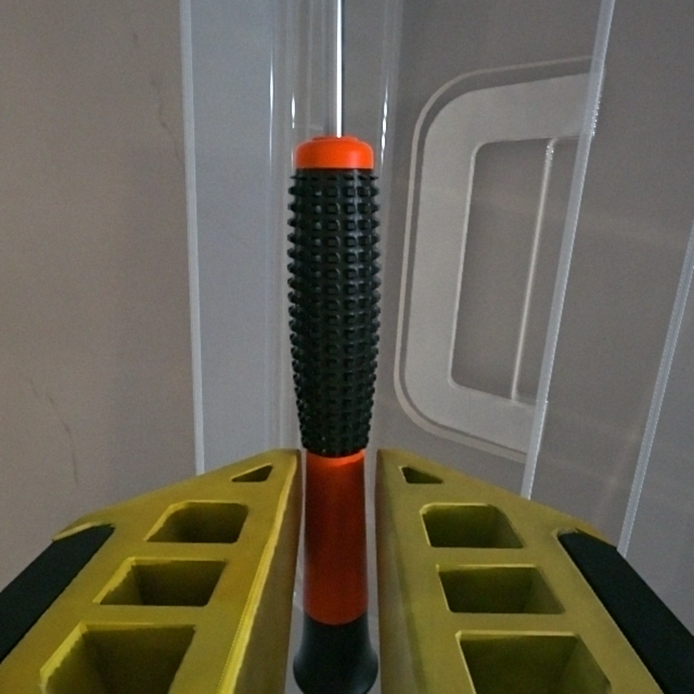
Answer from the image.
Compute the depth of the orange black screwdriver seen at (336,646) in camera coordinates. Measure in mm.
94 mm
Estimate how far from the lens the spot at (172,167) is. Measure in mm.
249 mm
the depth at the spot at (387,466), in mm?
83 mm
